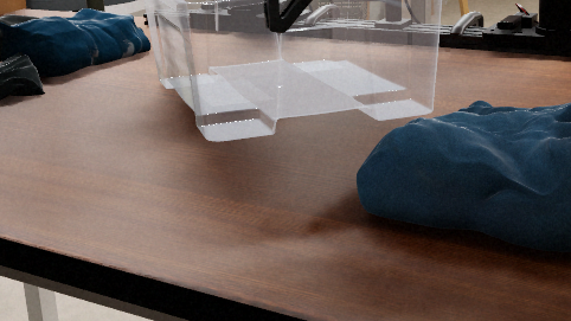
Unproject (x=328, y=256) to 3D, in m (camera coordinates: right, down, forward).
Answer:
(0.032, 0.071, 0.683)

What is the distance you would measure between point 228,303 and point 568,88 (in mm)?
601

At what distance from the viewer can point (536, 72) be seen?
114.4 cm

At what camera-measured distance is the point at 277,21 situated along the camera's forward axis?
2.766ft

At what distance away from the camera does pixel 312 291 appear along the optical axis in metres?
0.632

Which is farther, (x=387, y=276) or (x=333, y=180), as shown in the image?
(x=333, y=180)

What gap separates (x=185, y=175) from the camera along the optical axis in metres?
0.858

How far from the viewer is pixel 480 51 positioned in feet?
4.144

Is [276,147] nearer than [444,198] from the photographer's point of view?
No

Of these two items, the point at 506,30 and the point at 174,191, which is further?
the point at 506,30

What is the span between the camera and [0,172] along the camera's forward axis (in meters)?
0.892

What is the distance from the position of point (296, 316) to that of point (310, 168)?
276 mm

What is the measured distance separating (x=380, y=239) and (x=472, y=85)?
1.471ft

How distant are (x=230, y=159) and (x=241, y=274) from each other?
0.249 meters

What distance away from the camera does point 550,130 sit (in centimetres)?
74.0

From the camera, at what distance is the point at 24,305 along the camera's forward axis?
219.8 centimetres

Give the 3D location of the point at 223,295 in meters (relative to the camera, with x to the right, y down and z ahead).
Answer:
(-0.043, 0.093, 0.633)
